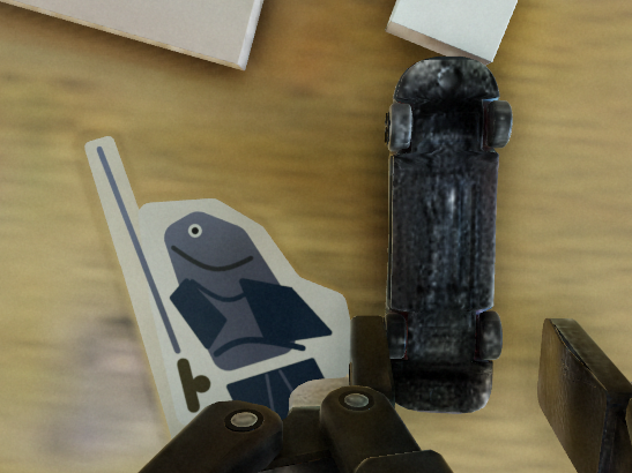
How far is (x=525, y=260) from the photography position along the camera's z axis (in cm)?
17.8

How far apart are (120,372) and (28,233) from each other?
4.1 cm

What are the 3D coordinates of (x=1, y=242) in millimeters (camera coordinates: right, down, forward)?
(-77, 2, 178)

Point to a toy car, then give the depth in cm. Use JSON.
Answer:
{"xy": [447, 155], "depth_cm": 15.4}

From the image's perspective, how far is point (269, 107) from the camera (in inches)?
6.83

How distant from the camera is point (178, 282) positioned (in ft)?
0.587

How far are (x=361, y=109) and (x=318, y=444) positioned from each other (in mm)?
86

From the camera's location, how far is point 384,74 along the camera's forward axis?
0.173 metres

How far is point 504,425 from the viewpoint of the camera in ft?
0.603

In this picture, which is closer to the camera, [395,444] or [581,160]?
[395,444]

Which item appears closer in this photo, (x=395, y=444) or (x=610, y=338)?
(x=395, y=444)

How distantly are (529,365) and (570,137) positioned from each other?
0.057 meters

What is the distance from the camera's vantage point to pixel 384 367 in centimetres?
13.8

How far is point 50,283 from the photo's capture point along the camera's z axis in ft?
0.588

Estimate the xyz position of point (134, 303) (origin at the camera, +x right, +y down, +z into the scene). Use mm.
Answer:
(-45, 17, 180)

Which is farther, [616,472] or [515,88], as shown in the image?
[515,88]

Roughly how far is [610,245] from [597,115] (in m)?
0.032

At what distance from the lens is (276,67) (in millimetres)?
172
